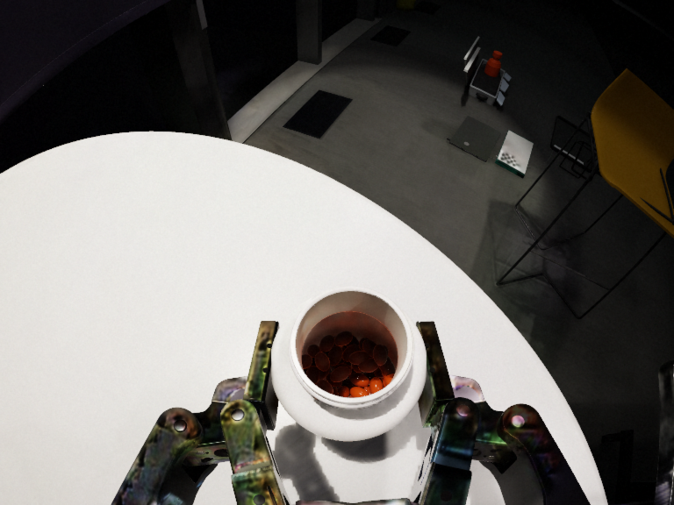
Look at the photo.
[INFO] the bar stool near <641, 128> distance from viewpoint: 85.4 cm
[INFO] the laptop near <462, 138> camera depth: 185.2 cm
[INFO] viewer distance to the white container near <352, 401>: 8.5 cm
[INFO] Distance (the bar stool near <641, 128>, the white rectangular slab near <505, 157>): 93.5 cm
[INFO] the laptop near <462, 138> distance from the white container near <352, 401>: 204.6 cm
